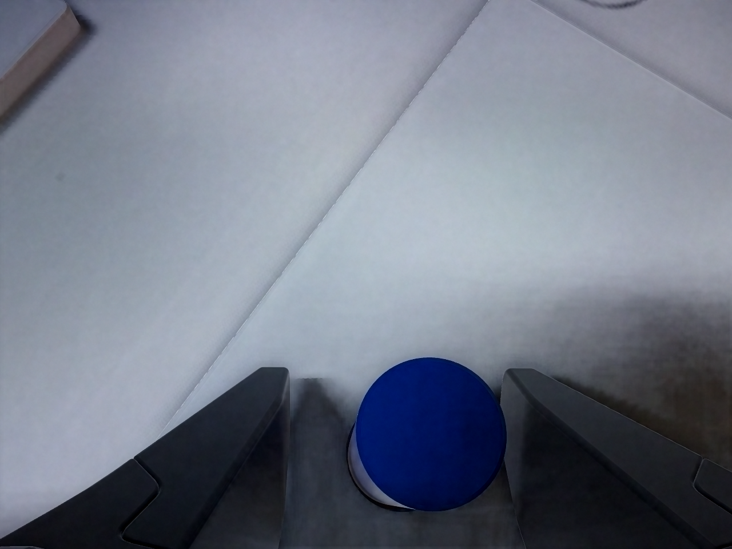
Which lies at the greater depth: the spot at pixel (599,492) or the spot at pixel (44,211)? The spot at pixel (44,211)
Report the point-to-point distance between the spot at pixel (167,482) and the blue upright cylinder at (427,422). Roughly 2.8 cm
What's the z-distance of the blue upright cylinder at (427,422) from the camera? Roughly 8.1 cm
Which of the spot at pixel (363,64) and the spot at pixel (398,176) is at the greater distance from the camera? The spot at pixel (363,64)
Camera distance of the spot at pixel (167,482)? Roughly 6.8 cm
